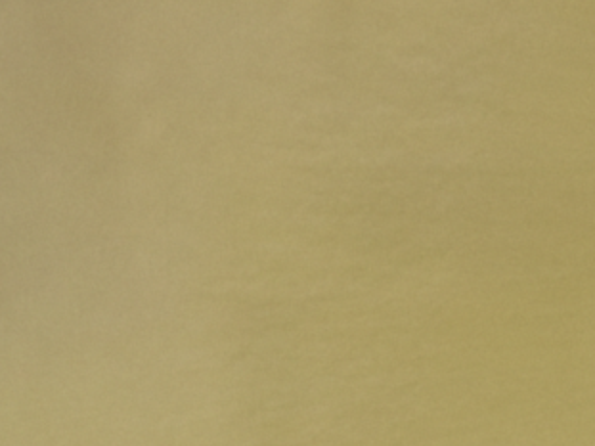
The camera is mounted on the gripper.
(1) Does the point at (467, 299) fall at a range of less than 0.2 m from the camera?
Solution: no
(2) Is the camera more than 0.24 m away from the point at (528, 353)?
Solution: yes
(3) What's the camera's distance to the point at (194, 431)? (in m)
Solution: Somewhere near 0.285 m.
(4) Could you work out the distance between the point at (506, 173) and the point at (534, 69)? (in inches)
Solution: approx 1.9 in
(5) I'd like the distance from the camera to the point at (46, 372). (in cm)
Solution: Roughly 24.4 cm from the viewpoint.
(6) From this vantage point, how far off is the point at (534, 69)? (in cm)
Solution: Looks like 32.1 cm.
